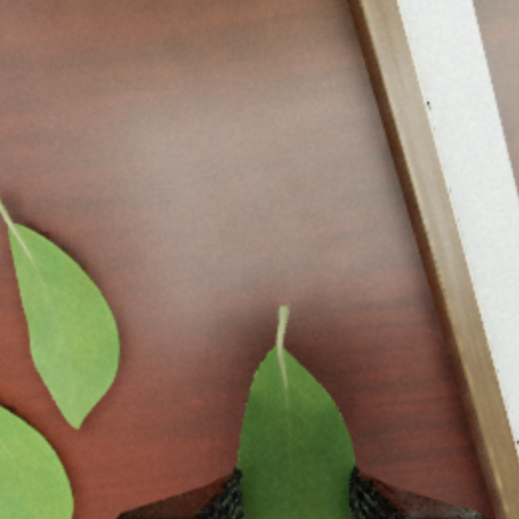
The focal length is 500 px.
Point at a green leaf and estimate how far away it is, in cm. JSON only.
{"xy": [310, 442], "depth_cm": 18.4}
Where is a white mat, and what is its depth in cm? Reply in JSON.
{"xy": [482, 204], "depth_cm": 19.8}
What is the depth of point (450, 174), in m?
0.196
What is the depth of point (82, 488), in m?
0.254
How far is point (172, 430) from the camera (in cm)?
24.6
